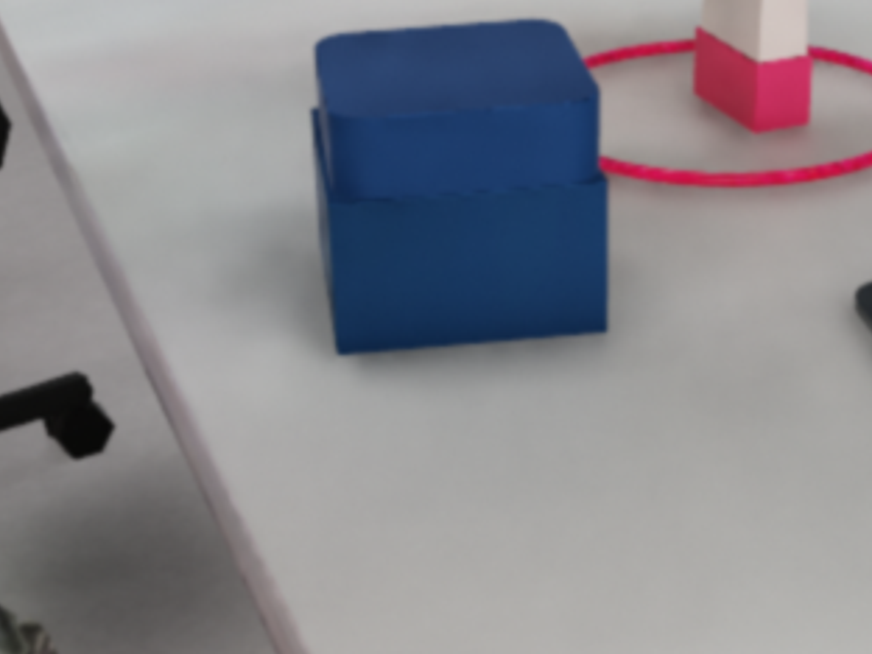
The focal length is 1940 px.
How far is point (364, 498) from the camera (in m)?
0.38
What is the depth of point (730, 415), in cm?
40.5
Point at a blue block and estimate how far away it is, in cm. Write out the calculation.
Location: (504, 149)
Endpoints: (316, 195), (603, 174)
Size in pixels = √((603 - 316)² + (195 - 174)²) = 288 px
Real size ≈ 6.3 cm
Distance from the camera = focal length × real size / size in pixels = 1940 × 6.3 / 288 = 42.4 cm
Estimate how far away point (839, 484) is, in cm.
37.8
